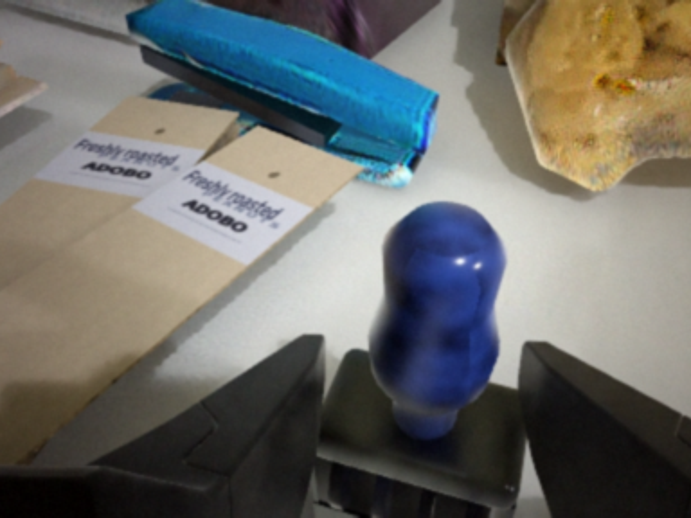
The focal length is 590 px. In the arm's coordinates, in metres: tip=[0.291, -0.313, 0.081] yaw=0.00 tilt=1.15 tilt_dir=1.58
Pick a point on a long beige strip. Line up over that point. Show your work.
Long beige strip: pixel (8, 344)
Where the gripper would land: (419, 392)
Gap right in the picture ≈ -0.095 m
Gap up in the picture ≈ 0.020 m
Picture right, in the arm's axes = (cos(yaw), sin(yaw)) = (cos(0.00), sin(0.00)) = (1.000, 0.000)
Picture up, in the arm's axes = (-sin(yaw), cos(yaw)) = (0.000, 1.000)
Move = gap right × picture right + gap up × picture up = -0.095 × (1.000, 0.000) + 0.020 × (0.000, 1.000) = (-0.095, 0.020) m
Target = tip + move = (0.291, -0.313) + (-0.095, 0.020) = (0.196, -0.293) m
Distance to move = √((-0.095)² + 0.020²) = 0.097 m
Lined up already (within 0.02 m)? 0.097 ≥ 0.02, so no
